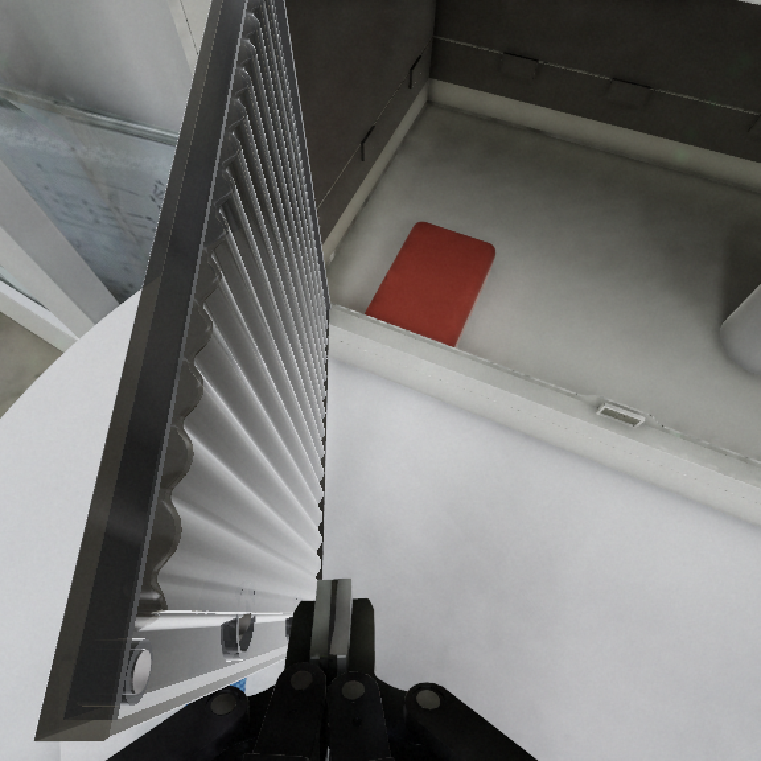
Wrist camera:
To center on the point at (x=525, y=530), the arm must translate right.
Lining the jaws up with the point at (x=323, y=168) requires a translation of 20 mm to the left and 175 mm up.
The lateral correction needed for the point at (x=526, y=445) is to the right.
